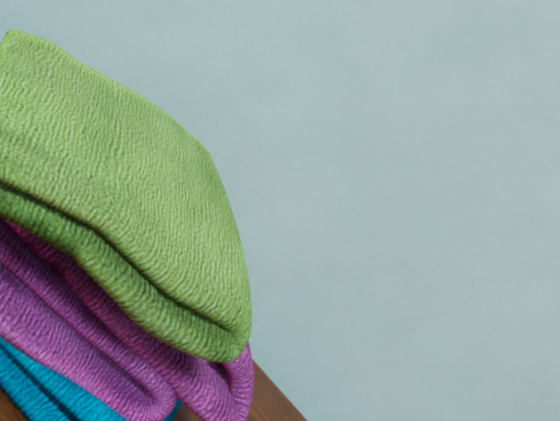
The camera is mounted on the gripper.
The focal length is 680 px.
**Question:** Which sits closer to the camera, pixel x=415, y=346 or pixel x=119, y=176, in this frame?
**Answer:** Pixel x=119, y=176

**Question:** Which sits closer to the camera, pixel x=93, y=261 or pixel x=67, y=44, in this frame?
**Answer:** Pixel x=93, y=261

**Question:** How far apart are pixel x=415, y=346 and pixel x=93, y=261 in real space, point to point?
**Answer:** 32.9 cm

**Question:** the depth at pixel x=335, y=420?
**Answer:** 53.9 cm

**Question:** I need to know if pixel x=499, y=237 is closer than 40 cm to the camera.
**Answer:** No

